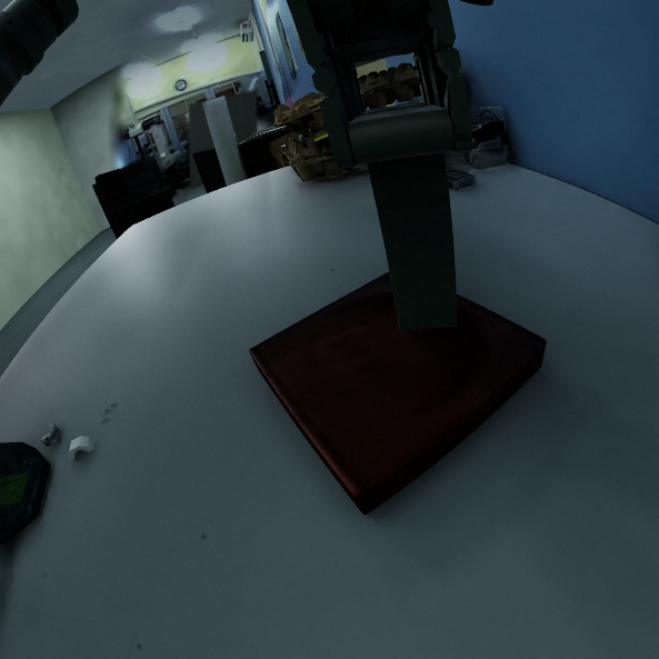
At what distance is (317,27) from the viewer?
0.067m

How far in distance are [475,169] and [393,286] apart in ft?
1.245

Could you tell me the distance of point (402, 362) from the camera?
0.141 m

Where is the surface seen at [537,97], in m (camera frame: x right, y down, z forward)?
(0.247, -0.276, 0.296)

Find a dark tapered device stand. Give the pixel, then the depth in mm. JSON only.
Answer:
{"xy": [8, 491], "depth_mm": 135}

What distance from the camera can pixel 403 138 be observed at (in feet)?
0.228

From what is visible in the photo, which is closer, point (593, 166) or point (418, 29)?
point (418, 29)

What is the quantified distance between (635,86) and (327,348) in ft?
1.140

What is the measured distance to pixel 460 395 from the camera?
4.74 inches

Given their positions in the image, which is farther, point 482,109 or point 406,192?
point 482,109

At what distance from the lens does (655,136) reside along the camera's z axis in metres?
0.171

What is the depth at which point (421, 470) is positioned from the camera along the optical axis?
11.4 centimetres

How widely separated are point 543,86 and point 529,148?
9.3cm

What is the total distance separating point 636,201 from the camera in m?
0.226

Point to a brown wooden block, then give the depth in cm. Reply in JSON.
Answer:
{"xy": [402, 381], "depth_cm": 13.3}

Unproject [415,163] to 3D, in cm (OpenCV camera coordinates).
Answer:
(2.5, -4.9, 9.3)

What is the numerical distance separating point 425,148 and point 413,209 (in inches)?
1.28

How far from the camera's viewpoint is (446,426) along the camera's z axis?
4.40 inches

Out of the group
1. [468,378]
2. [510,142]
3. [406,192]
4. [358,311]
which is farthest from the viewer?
[510,142]
